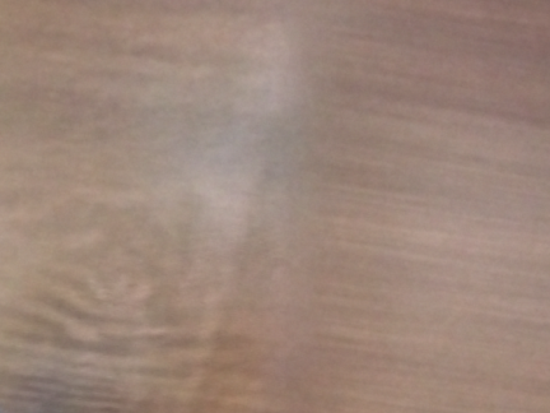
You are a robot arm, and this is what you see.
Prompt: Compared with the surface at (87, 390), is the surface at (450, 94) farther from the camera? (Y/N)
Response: N.

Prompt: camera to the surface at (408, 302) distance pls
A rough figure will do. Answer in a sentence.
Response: The depth is 0.15 m.

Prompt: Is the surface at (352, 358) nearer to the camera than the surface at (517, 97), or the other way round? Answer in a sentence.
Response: The surface at (517, 97) is in front.

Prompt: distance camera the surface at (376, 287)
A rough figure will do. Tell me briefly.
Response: Somewhere near 0.15 m.

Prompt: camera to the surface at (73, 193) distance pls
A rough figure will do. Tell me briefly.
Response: 0.14 m, roughly.

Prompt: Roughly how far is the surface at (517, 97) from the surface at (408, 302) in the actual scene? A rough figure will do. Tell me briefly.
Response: Close to 0.06 m.

